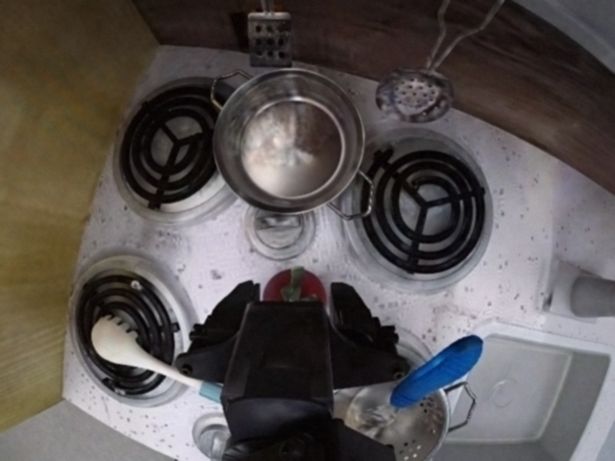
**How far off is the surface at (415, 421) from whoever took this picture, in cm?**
18.1 cm.

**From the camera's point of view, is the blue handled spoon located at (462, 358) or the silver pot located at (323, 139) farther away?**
The silver pot.

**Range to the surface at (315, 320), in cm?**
9.6 cm.

